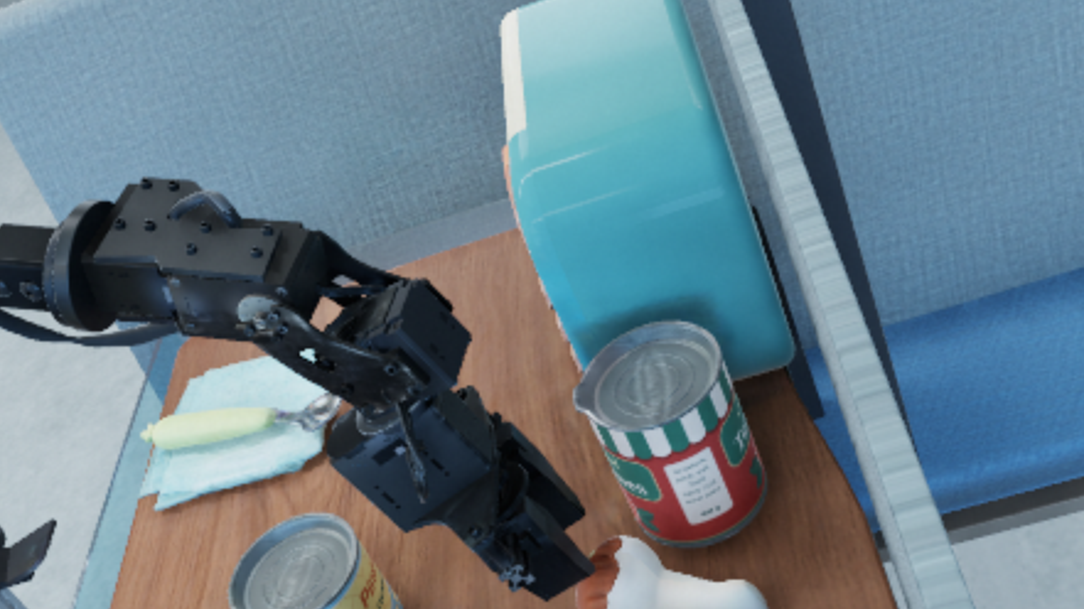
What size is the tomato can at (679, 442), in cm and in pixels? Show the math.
Physical size ≈ 10.4 cm
Edges: (625, 333), (727, 537)
Size in the image = √((727 − 625)² + (537 − 333)²) = 228 px
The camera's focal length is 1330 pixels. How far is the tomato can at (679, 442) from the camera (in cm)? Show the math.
Distance = focal length × physical size ÷ size in the image = 1330 × 10.4 ÷ 228 = 60.7 cm
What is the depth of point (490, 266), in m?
0.846
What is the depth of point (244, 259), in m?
0.466
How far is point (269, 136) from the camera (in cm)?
92.7
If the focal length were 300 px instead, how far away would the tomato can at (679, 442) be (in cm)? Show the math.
Distance = focal length × physical size ÷ size in the image = 300 × 10.4 ÷ 228 = 13.7 cm
